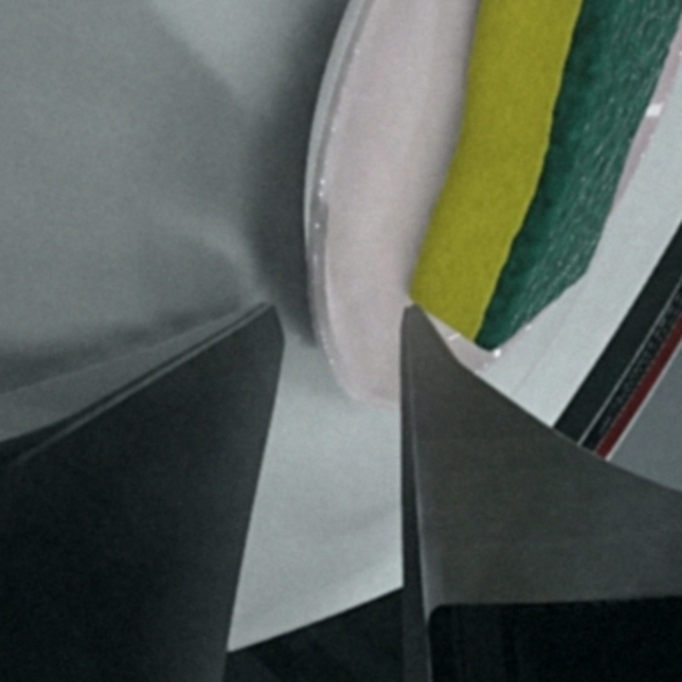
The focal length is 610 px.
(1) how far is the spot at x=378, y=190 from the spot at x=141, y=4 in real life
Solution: 2.6 in
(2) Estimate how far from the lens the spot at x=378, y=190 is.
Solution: 4.7 in
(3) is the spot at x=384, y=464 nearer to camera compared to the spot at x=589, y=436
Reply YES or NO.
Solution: YES
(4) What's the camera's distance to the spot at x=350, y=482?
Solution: 8.5 in
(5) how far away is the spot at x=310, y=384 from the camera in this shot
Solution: 6.0 in
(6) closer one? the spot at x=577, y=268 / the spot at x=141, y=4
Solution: the spot at x=141, y=4
